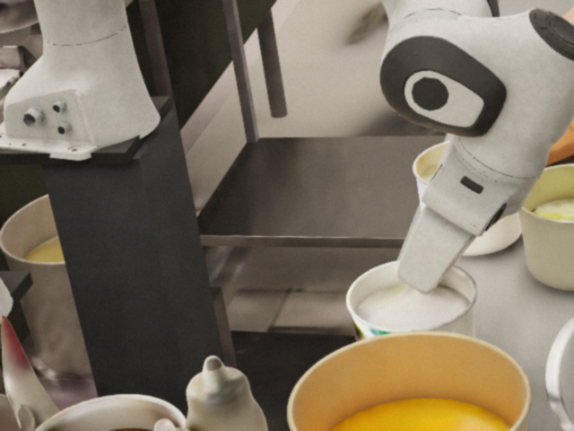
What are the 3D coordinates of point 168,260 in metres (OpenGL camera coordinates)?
(-0.158, -0.060, -2.000)

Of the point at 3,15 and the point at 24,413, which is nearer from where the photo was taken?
the point at 24,413

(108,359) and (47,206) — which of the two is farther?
(47,206)

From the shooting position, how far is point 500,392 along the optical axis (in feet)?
4.227

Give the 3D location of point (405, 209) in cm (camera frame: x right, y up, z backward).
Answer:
(24.5, 1.2, -309.6)

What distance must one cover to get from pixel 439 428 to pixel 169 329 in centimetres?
78.6

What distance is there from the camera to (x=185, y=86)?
10.697 feet

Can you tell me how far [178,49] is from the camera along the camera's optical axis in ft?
10.580

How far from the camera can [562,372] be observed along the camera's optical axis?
1.267m

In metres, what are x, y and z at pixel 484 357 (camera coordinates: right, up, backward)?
(0.170, -0.122, -1.290)

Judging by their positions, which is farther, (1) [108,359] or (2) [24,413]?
(1) [108,359]

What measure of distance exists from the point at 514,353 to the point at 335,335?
5.365 feet

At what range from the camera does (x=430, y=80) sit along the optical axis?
4.229 feet

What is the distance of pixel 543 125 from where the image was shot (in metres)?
1.307

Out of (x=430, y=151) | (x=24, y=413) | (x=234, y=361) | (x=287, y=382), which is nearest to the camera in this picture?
(x=24, y=413)

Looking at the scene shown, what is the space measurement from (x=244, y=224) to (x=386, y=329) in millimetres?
1780

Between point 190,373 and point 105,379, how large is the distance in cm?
12.3

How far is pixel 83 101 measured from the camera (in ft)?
6.187

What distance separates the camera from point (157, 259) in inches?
77.80

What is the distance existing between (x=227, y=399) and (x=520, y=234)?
1.698 feet

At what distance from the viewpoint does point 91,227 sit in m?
1.980

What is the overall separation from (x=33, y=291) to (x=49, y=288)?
0.119ft

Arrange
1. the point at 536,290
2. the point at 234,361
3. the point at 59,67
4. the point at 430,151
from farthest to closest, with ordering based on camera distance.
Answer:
the point at 234,361 → the point at 59,67 → the point at 430,151 → the point at 536,290
